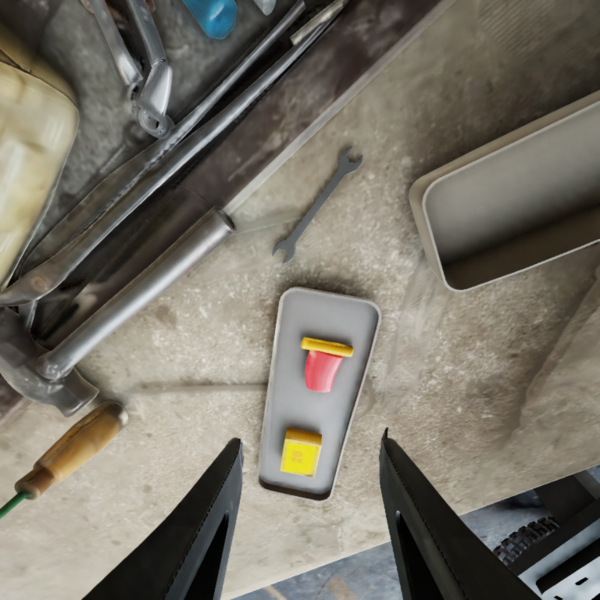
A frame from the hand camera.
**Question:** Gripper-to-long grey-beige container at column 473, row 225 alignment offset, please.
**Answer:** right by 4.6 in; up by 2.4 in

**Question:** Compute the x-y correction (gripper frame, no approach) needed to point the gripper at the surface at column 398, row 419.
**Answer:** right by 3.5 in; down by 4.9 in

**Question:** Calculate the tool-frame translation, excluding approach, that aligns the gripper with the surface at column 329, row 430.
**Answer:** right by 0.8 in; down by 5.4 in

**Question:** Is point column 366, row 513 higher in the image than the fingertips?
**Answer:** no

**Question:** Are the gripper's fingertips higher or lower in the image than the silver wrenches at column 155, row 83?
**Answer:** lower

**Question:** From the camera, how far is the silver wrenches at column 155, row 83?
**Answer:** 6.9 in

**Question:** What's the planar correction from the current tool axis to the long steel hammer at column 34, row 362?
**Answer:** left by 10.4 in; down by 2.7 in

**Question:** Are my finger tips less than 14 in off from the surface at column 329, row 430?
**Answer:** yes

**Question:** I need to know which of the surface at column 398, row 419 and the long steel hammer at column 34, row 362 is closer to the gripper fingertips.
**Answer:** the surface at column 398, row 419

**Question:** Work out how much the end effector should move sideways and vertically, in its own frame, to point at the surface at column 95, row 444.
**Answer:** left by 8.1 in; down by 5.6 in

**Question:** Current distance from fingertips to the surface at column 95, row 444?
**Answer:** 10.7 in

